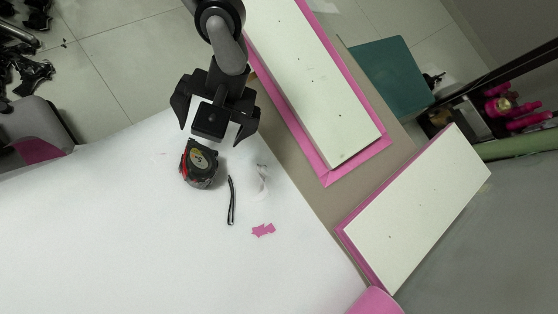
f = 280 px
lens-to-black scrap near [40, 23] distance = 51 in
more distant of the pink scrap near [260, 230] / the white board near [308, 100] = The white board
the black debris near [27, 67] camera depth = 47 in
